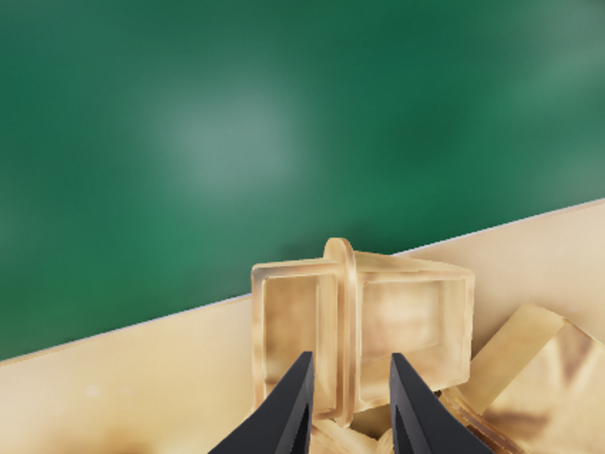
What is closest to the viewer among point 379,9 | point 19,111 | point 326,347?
point 326,347

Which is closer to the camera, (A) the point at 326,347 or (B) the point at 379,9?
(A) the point at 326,347

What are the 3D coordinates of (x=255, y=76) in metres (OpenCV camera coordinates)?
(-0.019, -0.068, 0.169)

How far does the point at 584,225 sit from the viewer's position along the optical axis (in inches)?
5.33

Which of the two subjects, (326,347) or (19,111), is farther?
(19,111)

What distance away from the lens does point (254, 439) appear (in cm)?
6.0

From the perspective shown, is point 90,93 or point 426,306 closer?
point 426,306

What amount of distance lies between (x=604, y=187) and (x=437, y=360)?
4.52 inches

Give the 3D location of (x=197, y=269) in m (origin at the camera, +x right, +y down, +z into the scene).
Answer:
(-0.049, 0.022, 0.172)

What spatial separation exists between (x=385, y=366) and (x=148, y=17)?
190 millimetres

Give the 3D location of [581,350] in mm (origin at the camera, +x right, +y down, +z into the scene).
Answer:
(111, 49, 115)

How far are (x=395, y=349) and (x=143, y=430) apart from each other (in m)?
0.126

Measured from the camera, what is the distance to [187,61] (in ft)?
0.570

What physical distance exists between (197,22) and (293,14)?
0.045 metres

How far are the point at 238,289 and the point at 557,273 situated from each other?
0.149 m

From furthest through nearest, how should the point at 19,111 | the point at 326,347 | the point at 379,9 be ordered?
the point at 19,111
the point at 379,9
the point at 326,347

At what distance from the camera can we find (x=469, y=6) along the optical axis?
0.155 m

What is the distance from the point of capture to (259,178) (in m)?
0.168

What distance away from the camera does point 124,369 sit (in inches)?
6.53

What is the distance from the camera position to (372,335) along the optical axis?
0.143 m

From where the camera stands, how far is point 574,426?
10.9 cm

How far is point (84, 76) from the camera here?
18.1cm

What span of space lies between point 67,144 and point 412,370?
18.5 centimetres
